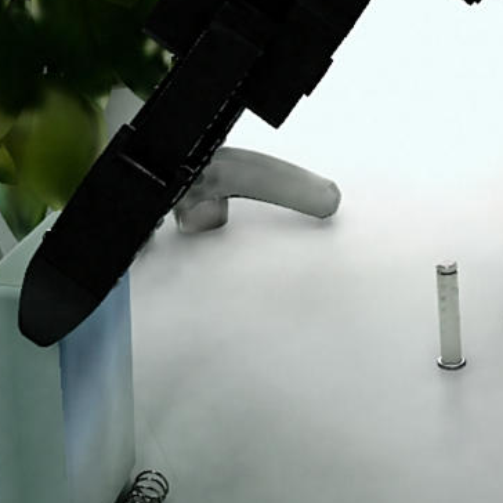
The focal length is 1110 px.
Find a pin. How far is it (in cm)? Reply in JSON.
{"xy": [448, 281], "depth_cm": 55.9}
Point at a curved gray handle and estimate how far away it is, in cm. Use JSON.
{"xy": [246, 183], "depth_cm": 79.9}
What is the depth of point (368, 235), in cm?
76.8
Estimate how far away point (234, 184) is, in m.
0.801
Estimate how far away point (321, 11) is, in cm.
33.5
